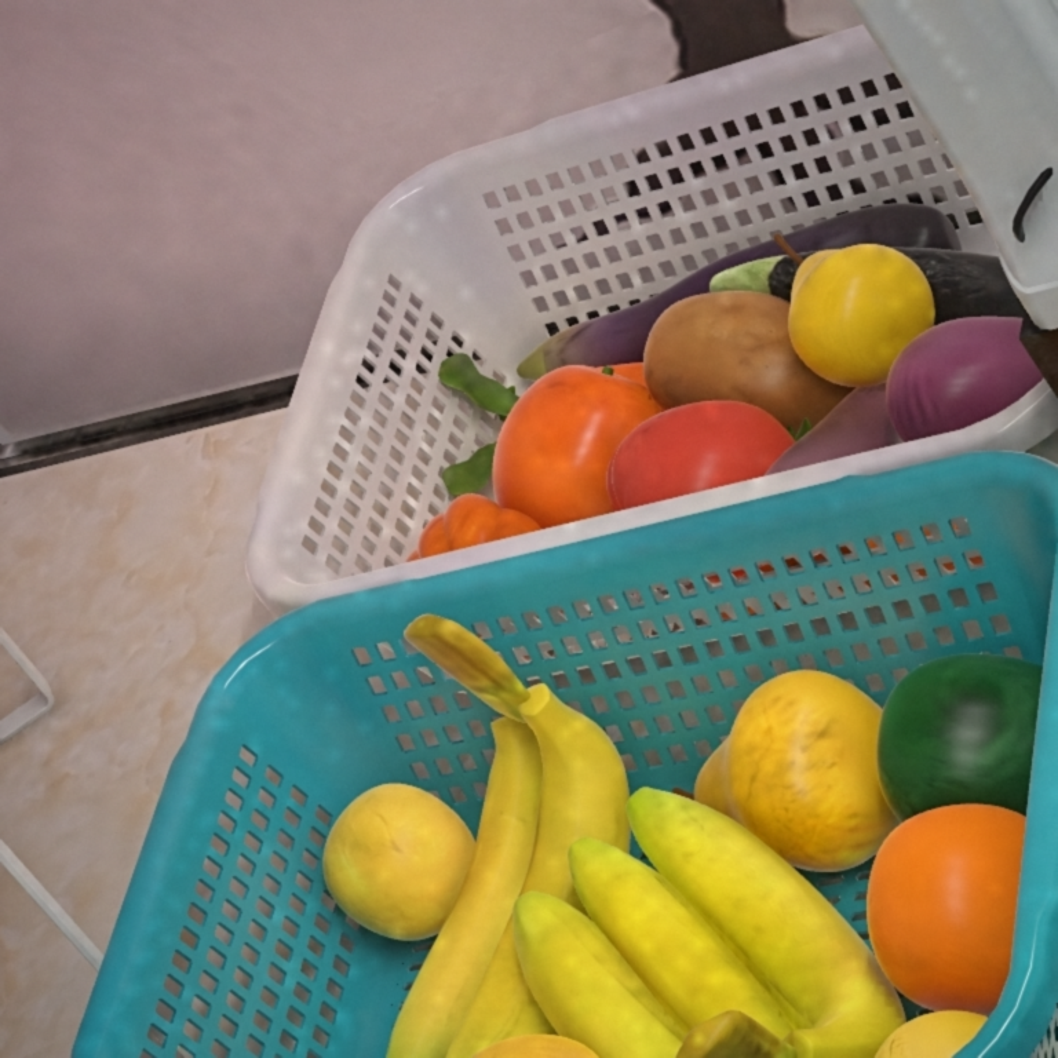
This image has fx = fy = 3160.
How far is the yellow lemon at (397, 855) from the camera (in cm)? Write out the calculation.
Real size ≈ 5.4 cm
Edge pixels: (363, 925), (429, 793)
Apparent size = √((429 - 363)² + (925 - 793)²) = 148 px
Distance from the camera = focal length · real size / apparent size = 3160 · 5.4 / 148 = 115.3 cm
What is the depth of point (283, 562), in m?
1.225
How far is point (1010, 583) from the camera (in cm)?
107.4
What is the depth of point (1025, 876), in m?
0.921
